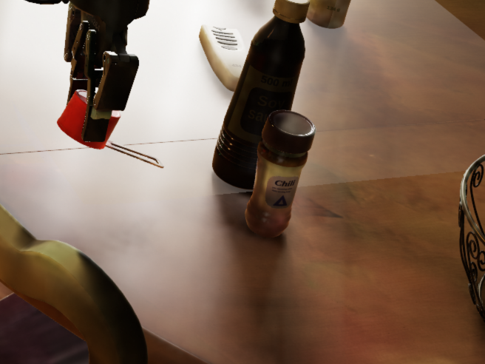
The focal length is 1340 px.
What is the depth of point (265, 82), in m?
1.319
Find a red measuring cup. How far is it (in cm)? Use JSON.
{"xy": [77, 113], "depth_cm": 124.9}
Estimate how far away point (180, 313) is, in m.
1.176
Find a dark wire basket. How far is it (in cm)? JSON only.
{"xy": [469, 215], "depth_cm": 121.3}
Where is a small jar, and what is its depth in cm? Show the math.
Position in the image: (271, 211)
Endpoints: (253, 184), (294, 196)
Span in pixels = √((294 - 253)² + (196 - 184)²) = 43 px
True span ≈ 4.1 cm
Distance = focal length · true span / span in pixels = 1340 · 4.1 / 43 = 127.8 cm
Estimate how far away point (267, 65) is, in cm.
131.1
